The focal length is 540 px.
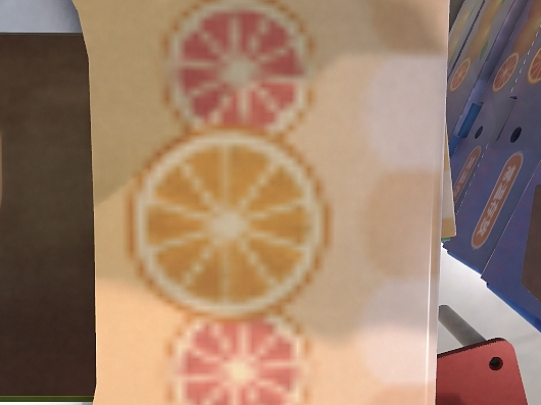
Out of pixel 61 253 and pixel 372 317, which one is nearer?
pixel 372 317

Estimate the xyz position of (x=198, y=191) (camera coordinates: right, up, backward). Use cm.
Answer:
(-1.3, 0.2, -9.9)

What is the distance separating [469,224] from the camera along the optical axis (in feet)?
1.32

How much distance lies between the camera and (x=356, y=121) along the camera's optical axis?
10.0 cm

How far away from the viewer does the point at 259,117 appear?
3.88 inches

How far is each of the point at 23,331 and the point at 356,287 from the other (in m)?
0.14

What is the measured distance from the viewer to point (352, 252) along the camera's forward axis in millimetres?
102

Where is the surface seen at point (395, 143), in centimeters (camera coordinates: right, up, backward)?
(2.3, 1.1, -10.0)

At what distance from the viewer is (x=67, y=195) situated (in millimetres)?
191

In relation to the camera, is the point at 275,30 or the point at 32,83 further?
the point at 32,83

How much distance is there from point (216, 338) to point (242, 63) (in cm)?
5.1

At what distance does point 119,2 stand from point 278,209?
0.05 meters

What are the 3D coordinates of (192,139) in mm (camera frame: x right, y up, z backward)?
(-14, 11, -98)

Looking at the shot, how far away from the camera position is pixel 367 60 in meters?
0.10

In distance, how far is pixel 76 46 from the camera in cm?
18.6

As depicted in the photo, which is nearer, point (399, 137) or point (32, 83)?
point (399, 137)

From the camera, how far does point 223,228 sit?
0.10m

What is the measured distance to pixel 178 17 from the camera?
3.77 inches

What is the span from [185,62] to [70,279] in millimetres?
124

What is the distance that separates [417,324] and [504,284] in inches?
9.16

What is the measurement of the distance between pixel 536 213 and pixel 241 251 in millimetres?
53
